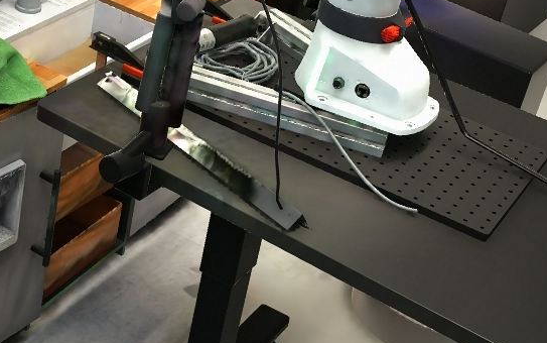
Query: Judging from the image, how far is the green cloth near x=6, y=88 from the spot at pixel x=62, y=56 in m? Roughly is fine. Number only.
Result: 0.4
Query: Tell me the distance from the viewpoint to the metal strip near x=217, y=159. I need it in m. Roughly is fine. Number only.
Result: 1.7
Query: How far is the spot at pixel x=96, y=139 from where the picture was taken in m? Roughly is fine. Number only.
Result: 1.7
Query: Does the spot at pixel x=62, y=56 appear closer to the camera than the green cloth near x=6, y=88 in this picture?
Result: no
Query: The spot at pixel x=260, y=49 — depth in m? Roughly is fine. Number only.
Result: 1.9
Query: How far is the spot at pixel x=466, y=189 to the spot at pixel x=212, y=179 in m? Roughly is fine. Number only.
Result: 0.4
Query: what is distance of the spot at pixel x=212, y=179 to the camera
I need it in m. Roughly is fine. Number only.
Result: 1.6
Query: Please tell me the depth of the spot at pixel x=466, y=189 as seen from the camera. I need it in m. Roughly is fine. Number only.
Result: 1.7
